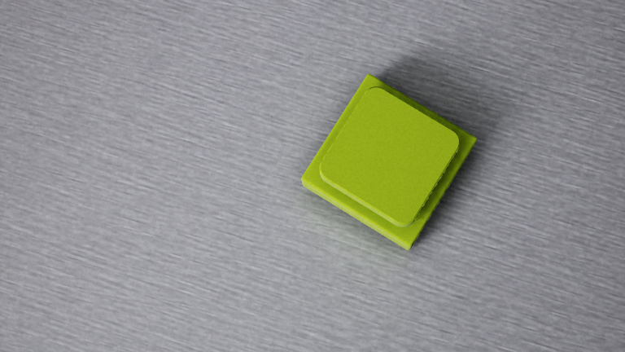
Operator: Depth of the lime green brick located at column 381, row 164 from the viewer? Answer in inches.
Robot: About 10.7 inches.
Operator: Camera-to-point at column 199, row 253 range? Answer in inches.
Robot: About 11.2 inches.
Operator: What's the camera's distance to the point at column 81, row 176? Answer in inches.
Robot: About 11.4 inches.
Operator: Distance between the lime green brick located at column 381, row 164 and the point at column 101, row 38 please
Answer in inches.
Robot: About 3.2 inches.
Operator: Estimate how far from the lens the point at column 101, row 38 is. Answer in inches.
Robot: About 11.6 inches.
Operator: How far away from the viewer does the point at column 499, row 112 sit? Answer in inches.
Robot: About 11.3 inches.
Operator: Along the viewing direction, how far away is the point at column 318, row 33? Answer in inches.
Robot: About 11.6 inches.
